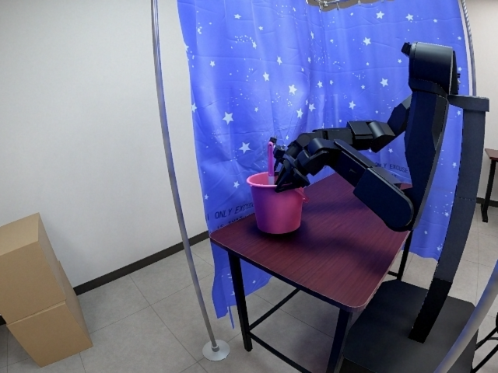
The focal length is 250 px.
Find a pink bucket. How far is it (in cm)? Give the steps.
Pixel: (265, 200)
Endpoints: (254, 207), (305, 195)
Size in the image = √((305 - 254)² + (207 - 195)²) = 52 px
Actual size ≈ 17.7 cm
Distance from the camera = focal length · actual size / size in the image = 250 · 17.7 / 52 = 85.1 cm
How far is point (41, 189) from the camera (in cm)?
129.2
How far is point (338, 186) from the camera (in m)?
1.270
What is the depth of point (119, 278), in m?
1.774
